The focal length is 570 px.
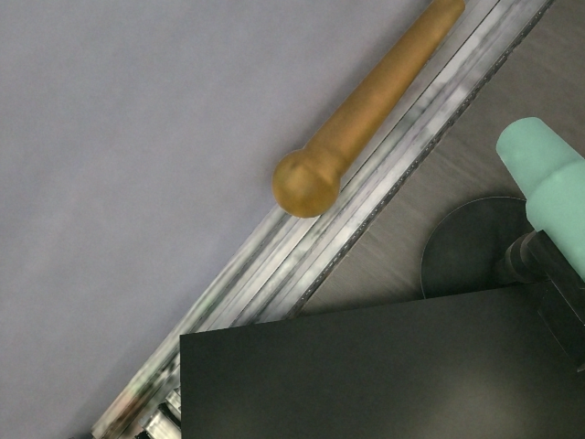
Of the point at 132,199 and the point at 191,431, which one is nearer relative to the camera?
the point at 132,199

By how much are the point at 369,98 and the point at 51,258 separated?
0.880ft

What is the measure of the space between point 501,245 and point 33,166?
29.9 centimetres

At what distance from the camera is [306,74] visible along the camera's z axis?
0.40 meters

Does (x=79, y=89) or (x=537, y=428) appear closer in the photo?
(x=79, y=89)

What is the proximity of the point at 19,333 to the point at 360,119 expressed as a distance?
0.28m

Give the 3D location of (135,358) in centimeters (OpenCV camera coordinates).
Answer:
(-13.3, 11.8, 48.8)

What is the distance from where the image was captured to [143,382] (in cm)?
50.7

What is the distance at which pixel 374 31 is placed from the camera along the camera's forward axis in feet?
1.46

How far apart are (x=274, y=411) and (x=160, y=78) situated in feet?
0.81

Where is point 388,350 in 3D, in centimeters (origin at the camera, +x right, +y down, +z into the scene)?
(6.5, 8.8, 38.7)

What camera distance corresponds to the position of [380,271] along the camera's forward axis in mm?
432

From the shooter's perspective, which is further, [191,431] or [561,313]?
[191,431]

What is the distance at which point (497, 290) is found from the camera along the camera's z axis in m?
0.37

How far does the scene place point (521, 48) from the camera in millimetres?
437

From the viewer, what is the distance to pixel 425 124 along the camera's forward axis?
0.47 m

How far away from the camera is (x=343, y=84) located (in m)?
0.46

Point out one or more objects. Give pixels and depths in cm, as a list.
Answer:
- brown rod (314,188): 43.1 cm
